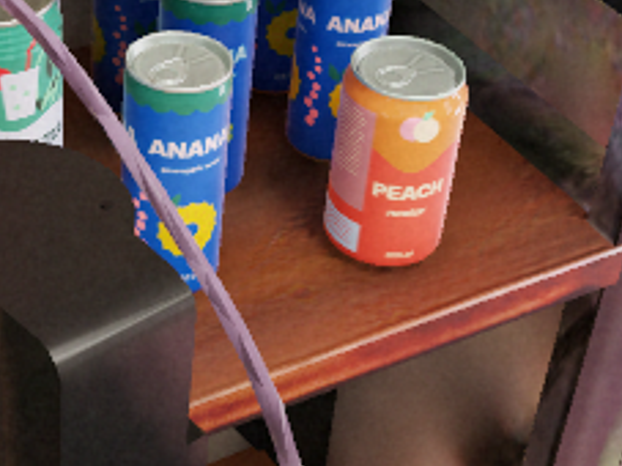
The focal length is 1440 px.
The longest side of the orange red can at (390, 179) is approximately 12.3 centimetres.
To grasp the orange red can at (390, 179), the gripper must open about 6.3 centimetres.
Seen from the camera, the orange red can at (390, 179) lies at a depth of 74.1 centimetres.
